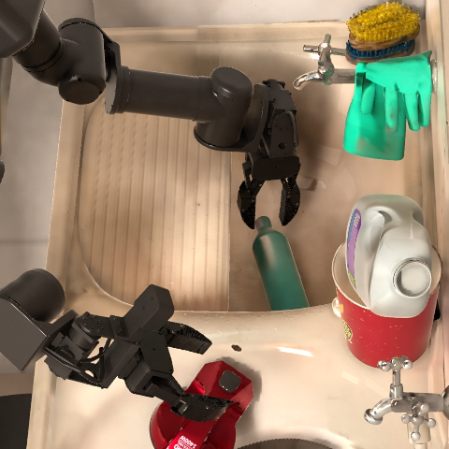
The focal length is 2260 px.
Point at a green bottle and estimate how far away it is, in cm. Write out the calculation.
Position in the image: (293, 294)
Endpoints: (258, 270), (293, 259)
Apparent size = √((293 − 258)² + (270 − 259)²) = 37 px
Physical size ≈ 6.3 cm
Depth = focal length × physical size / apparent size = 2260 × 6.3 / 37 = 384.8 cm
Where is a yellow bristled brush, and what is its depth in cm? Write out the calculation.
Position in the image: (365, 28)
Endpoints: (349, 35), (418, 15)
Apparent size = √((418 − 349)² + (35 − 15)²) = 72 px
Physical size ≈ 12.2 cm
Depth = focal length × physical size / apparent size = 2260 × 12.2 / 72 = 382.9 cm
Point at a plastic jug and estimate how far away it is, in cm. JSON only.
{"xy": [383, 277], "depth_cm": 308.0}
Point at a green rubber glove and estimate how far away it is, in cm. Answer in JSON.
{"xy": [366, 134], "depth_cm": 353.9}
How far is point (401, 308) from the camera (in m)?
3.10
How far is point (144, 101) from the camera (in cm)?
362.9
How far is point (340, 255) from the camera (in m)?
3.33
